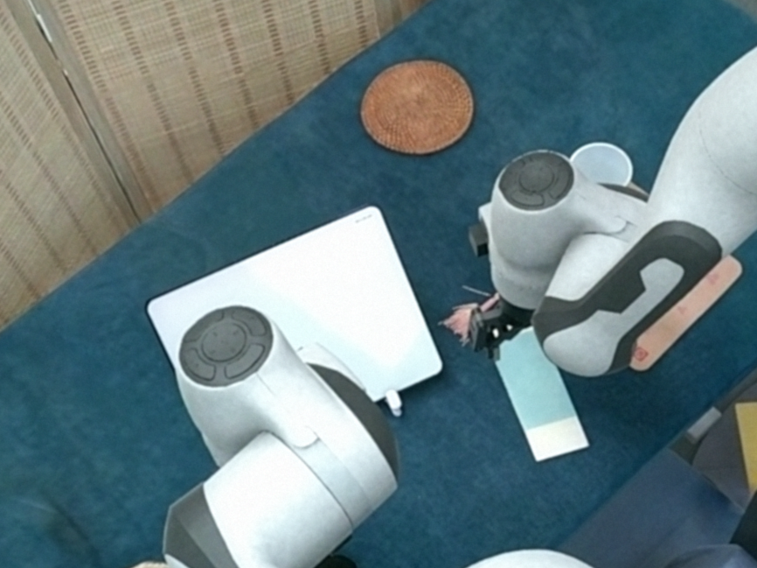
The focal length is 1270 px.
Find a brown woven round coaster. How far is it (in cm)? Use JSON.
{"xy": [432, 105], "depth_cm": 173.3}
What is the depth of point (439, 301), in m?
1.610
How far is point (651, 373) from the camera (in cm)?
154.0
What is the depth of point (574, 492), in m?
1.485
